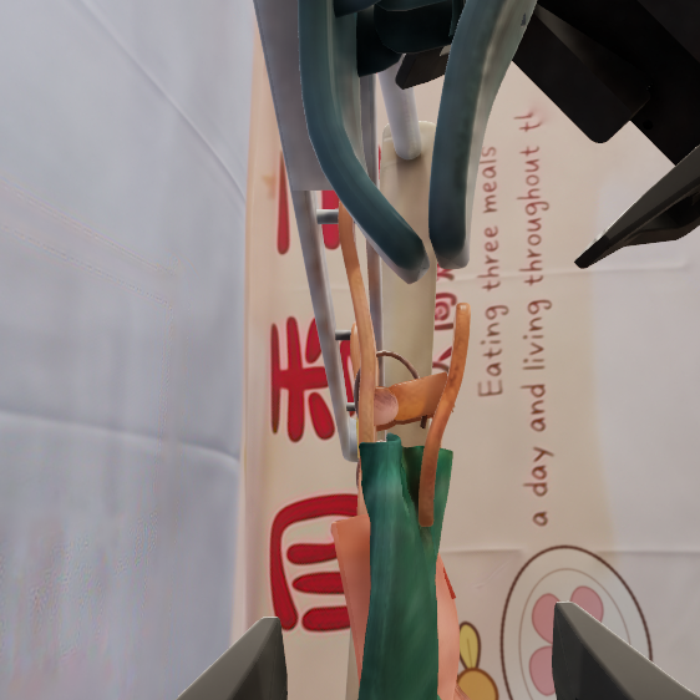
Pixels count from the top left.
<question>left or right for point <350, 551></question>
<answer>Left</answer>
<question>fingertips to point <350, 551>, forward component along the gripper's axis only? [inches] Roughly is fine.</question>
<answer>2 inches</answer>
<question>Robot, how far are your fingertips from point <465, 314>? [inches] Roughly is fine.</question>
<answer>3 inches</answer>
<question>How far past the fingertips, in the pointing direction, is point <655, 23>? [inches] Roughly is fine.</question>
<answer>7 inches</answer>
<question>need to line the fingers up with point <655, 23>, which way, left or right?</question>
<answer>Right</answer>
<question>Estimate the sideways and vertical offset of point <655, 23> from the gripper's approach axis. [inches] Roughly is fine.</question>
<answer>3 inches to the right and 4 inches up</answer>
